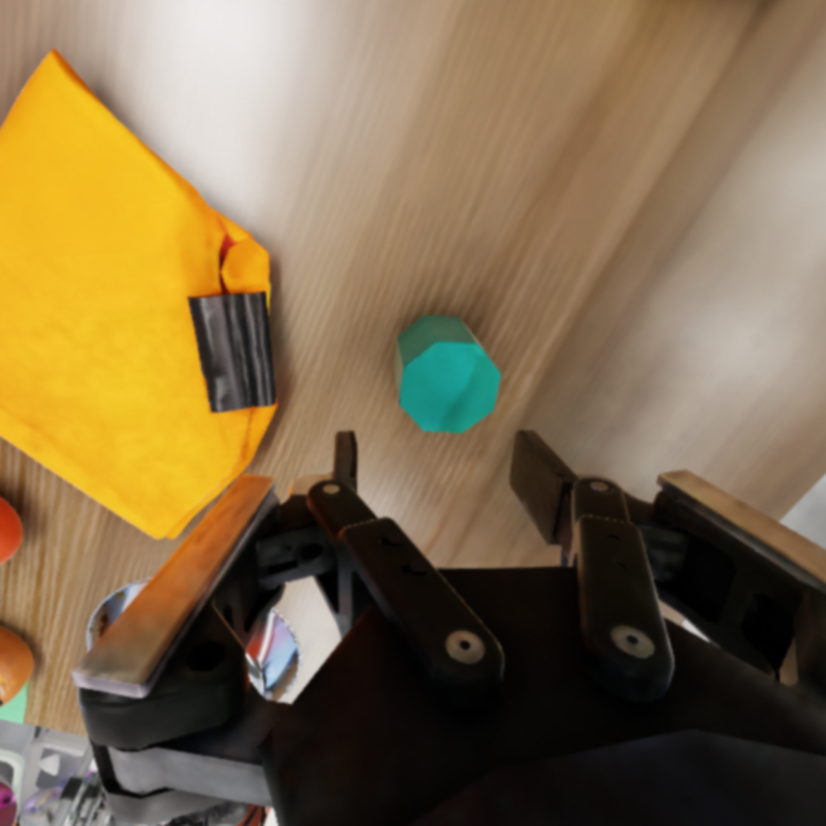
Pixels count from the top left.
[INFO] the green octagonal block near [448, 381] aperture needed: 3.7 centimetres.
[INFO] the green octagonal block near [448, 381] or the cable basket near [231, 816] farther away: The cable basket.
